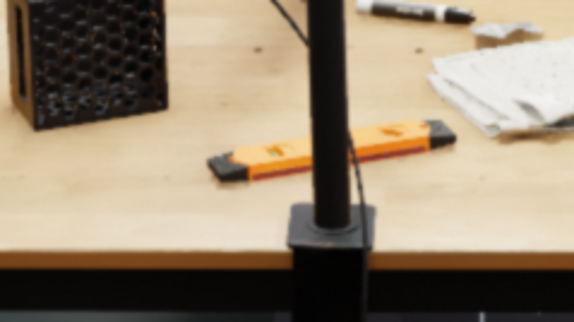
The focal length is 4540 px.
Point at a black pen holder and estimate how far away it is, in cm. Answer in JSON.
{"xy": [68, 20], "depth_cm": 434.4}
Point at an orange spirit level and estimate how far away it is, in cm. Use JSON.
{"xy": [224, 167], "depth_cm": 418.0}
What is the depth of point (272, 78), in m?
4.405
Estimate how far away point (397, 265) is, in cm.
404.6
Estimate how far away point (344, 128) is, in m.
4.038
